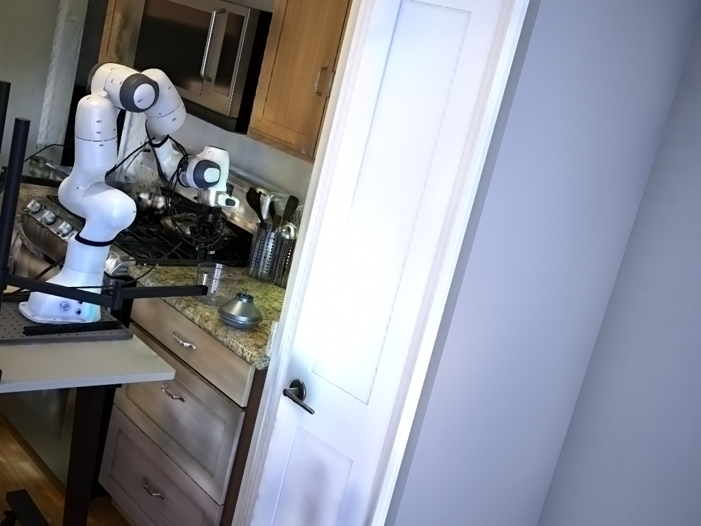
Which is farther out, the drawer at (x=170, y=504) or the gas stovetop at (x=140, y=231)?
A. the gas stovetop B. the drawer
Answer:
A
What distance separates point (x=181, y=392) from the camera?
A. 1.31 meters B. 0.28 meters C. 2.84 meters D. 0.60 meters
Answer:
C
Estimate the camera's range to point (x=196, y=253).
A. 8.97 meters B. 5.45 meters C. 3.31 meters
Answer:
C
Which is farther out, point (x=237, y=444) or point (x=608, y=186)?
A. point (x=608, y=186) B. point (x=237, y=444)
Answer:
B
